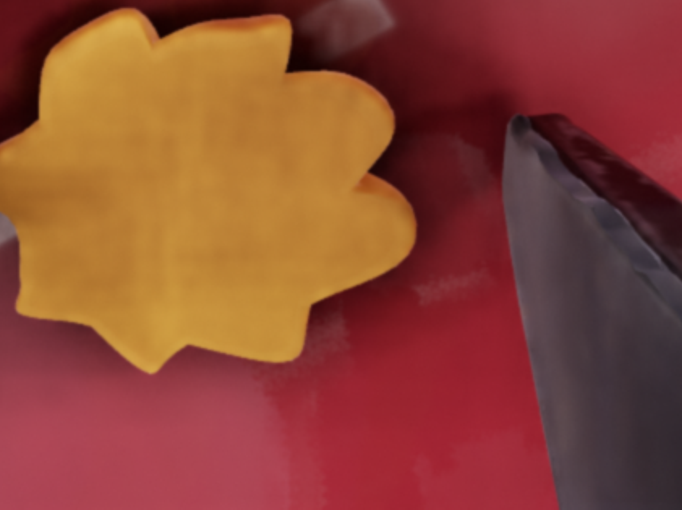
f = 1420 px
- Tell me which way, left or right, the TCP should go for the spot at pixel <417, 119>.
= right
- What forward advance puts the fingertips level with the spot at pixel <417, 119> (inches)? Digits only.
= 0.3
